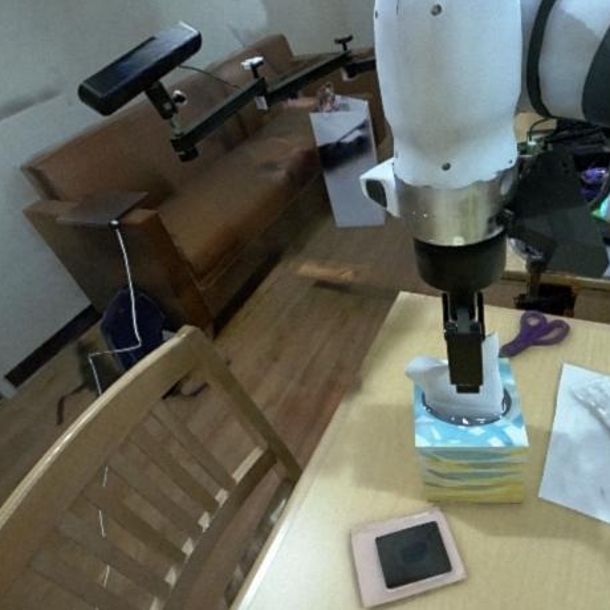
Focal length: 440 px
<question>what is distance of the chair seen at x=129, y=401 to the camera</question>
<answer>69.0 centimetres</answer>
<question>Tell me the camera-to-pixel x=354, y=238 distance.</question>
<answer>237.0 centimetres</answer>
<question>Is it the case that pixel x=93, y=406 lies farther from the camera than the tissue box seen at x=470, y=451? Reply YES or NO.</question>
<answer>YES</answer>
